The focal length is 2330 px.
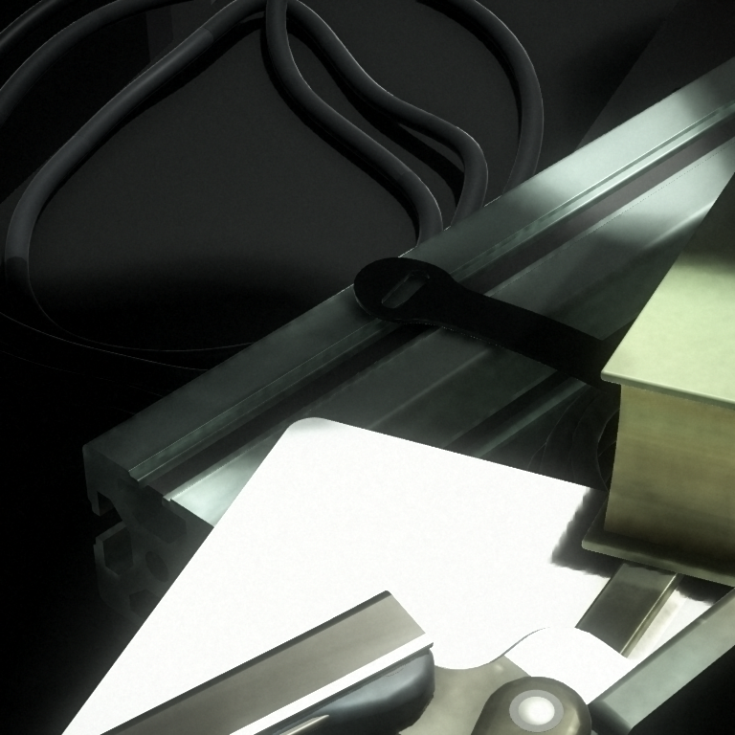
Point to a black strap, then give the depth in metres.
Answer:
(575, 346), 0.459 metres

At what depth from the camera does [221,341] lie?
550mm

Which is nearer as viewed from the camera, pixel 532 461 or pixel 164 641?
pixel 164 641

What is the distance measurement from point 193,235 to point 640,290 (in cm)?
14.0

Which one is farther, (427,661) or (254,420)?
(254,420)

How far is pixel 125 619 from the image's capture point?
0.463 metres

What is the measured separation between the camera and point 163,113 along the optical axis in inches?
25.03

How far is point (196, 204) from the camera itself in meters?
0.599

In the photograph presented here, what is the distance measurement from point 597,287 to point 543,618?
0.109 m

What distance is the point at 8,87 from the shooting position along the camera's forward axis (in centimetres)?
62.1

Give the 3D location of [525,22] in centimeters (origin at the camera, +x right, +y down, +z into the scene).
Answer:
(4.6, -9.9, 67.2)

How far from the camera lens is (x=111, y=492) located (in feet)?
1.441

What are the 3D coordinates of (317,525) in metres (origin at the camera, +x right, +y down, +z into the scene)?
(-0.009, 0.028, 0.408)

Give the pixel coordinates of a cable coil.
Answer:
(80,354)

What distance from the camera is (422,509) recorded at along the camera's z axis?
1.345 ft

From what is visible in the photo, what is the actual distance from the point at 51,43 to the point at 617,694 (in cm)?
41.5

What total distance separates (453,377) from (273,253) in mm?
136

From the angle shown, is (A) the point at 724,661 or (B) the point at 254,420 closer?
(A) the point at 724,661

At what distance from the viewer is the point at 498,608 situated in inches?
15.35
